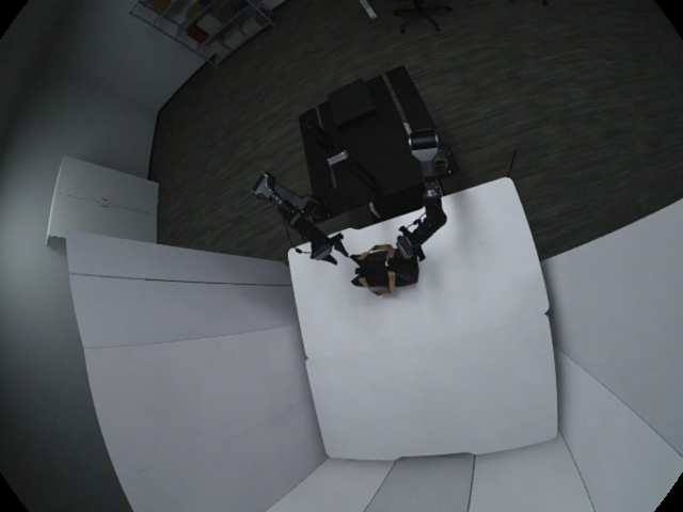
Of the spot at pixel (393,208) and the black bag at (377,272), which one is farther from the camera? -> spot at pixel (393,208)
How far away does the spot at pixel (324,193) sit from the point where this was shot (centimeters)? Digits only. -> 142.2
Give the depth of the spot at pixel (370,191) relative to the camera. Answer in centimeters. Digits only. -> 130.4
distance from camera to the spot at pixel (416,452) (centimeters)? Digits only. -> 106.7
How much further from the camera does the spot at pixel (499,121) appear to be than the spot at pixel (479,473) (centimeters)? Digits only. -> 88.2
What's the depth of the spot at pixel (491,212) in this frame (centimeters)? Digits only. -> 105.4
